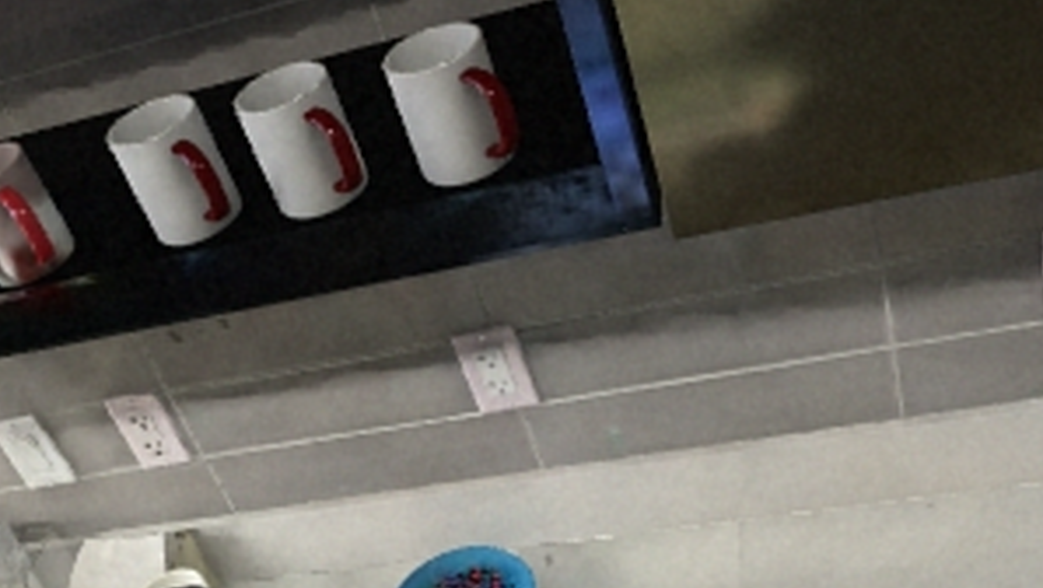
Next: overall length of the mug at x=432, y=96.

11.9 cm.

